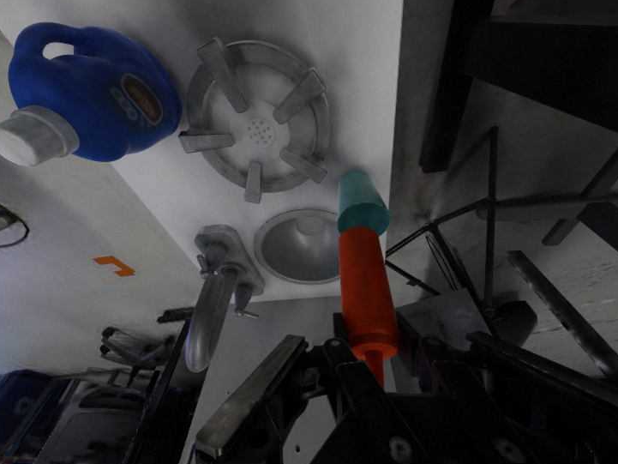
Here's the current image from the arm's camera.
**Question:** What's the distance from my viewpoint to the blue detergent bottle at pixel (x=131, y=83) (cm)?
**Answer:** Estimated at 15.3 cm.

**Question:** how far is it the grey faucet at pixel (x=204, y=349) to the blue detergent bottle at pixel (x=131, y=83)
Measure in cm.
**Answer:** 21.5 cm

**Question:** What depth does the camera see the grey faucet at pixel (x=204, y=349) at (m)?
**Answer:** That's 0.210 m.

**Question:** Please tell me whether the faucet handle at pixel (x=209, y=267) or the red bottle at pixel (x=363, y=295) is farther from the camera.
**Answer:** The faucet handle, I'd say.

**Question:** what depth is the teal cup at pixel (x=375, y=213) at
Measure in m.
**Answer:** 0.241 m from the camera.

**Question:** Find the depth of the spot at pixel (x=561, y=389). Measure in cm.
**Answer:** 7.8 cm from the camera.

